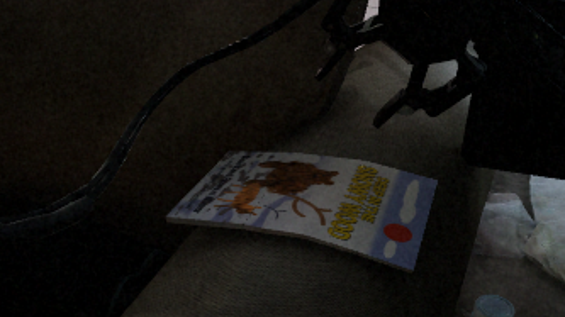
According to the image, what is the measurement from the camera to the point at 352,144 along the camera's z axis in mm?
817

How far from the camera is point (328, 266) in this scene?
2.091 ft

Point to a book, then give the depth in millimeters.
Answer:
[274,204], 703 millimeters

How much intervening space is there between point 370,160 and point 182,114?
24.5 cm

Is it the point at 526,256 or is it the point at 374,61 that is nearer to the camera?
the point at 526,256

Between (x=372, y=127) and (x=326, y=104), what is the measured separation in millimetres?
66

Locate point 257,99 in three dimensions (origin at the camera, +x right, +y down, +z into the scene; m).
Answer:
(-0.029, -0.069, 0.876)

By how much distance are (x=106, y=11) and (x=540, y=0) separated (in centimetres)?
50.6

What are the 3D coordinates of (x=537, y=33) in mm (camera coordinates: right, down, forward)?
(171, -84, 504)

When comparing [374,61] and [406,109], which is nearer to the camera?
[406,109]

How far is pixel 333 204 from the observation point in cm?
70.5

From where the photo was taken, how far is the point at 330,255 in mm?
651

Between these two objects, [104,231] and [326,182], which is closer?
[326,182]

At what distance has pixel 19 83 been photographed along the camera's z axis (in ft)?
3.155

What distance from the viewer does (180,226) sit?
3.172 ft

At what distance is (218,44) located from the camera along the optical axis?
2.837 ft

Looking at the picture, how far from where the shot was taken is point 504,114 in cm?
84.0

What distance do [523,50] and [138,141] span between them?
1.777 ft
